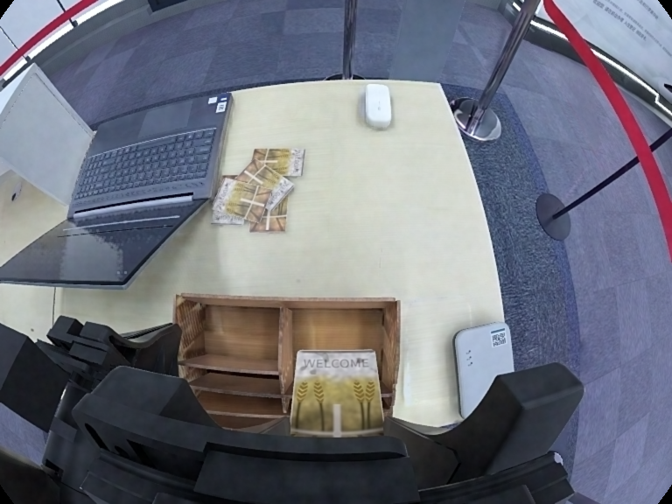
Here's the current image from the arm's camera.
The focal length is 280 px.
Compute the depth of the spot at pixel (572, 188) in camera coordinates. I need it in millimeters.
1291 millimeters
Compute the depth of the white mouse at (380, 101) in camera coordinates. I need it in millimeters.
424 millimeters
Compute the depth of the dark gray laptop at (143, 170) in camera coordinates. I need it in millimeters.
404 millimeters
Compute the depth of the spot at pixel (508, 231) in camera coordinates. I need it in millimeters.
1196 millimeters
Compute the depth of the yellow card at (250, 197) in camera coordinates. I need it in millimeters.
395 millimeters
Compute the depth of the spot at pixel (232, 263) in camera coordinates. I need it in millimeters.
375 millimeters
